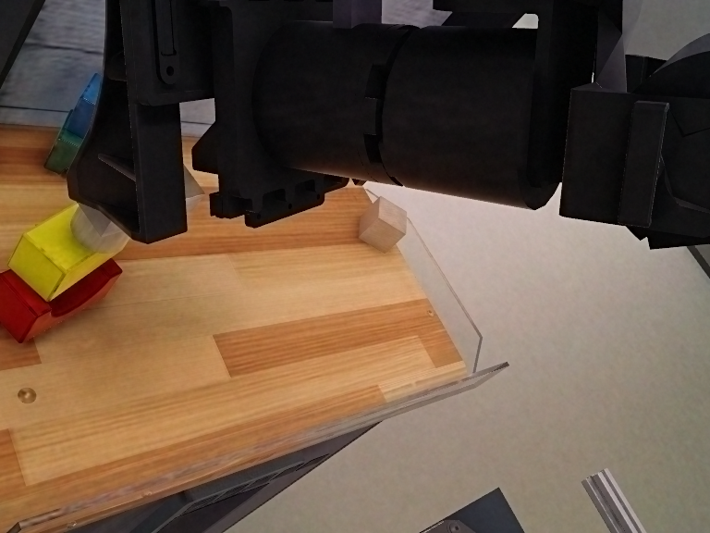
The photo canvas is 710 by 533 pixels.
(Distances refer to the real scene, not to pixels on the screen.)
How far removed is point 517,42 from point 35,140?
0.350 meters

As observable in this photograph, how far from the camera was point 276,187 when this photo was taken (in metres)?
0.285

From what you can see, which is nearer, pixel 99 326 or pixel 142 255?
pixel 99 326

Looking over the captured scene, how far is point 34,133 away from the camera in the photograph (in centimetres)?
46.1

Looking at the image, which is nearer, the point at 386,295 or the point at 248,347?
the point at 248,347

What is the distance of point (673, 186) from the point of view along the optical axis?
0.606ft

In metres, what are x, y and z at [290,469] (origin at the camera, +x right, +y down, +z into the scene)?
(-0.051, 0.162, 0.572)

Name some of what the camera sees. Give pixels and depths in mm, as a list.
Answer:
- wooden cube (387, 225): 592 mm
- yellow block (37, 253): 348 mm

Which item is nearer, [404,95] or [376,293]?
[404,95]

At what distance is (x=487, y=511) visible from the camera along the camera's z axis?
1.557ft

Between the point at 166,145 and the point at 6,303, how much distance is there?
0.528 feet

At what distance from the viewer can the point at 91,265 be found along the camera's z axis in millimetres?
379

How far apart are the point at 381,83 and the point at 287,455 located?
14.93 inches

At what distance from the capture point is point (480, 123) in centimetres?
21.5

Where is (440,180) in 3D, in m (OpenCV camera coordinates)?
(0.028, -0.028, 0.237)

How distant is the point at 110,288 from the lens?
0.414 metres

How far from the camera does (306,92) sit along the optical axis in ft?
0.815
